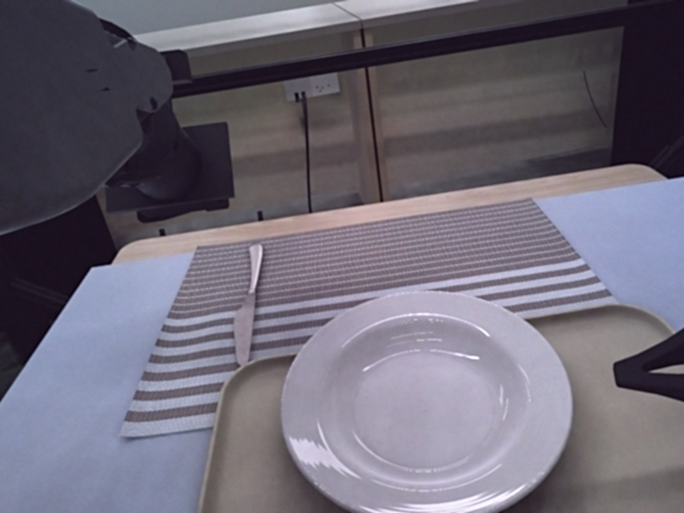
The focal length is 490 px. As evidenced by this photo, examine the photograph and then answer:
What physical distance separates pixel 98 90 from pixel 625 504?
374 millimetres

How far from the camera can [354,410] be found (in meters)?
0.379

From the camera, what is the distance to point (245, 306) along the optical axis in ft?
1.723

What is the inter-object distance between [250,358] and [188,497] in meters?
0.136

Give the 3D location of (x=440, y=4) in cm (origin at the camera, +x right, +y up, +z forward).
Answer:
(32.2, 82.3, 158.7)

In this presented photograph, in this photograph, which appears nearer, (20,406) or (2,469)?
(2,469)

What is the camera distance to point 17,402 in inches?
18.36

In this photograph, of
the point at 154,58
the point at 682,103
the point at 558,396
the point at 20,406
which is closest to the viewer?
the point at 154,58

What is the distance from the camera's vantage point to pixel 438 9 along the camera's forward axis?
5.102ft

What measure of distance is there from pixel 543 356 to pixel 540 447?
79 millimetres

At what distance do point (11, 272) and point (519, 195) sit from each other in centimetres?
147.1

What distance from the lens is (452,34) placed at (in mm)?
1177

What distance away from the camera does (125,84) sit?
244 mm

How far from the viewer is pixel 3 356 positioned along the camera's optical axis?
1.670 meters

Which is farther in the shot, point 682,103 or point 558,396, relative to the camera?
point 682,103

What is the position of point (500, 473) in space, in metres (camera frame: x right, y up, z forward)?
(0.097, -0.133, 0.295)

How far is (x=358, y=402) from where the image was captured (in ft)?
1.262
